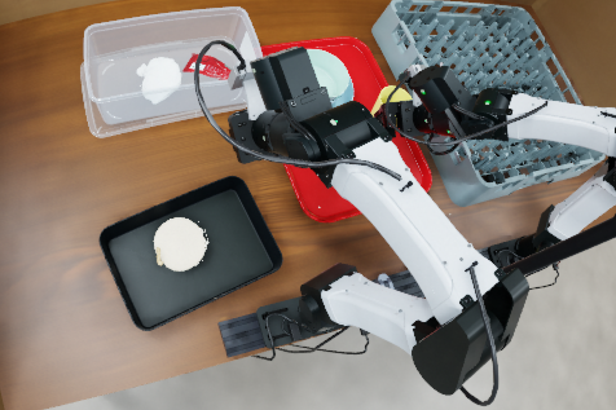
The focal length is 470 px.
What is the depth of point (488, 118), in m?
0.657
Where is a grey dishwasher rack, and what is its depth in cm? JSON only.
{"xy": [390, 42], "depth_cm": 96.9}
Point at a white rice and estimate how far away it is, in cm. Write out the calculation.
Position in the image: (172, 238)
Edge pixels: (167, 221), (193, 265)
Apparent size = √((193 - 167)² + (265 - 221)²) = 51 px
Real size ≈ 8.7 cm
Distance from the camera = focal length · real size / apparent size = 470 · 8.7 / 51 = 80.2 cm
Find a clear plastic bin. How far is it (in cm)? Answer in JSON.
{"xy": [185, 30], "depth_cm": 81.0}
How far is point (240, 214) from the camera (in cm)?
82.0
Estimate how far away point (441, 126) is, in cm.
73.5
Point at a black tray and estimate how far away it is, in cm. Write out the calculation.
Position in the image: (240, 219)
Edge pixels: (116, 284), (262, 217)
Apparent size = √((262 - 116)² + (284 - 217)²) = 161 px
Real size ≈ 27.3 cm
Distance from the camera = focal length · real size / apparent size = 470 · 27.3 / 161 = 79.7 cm
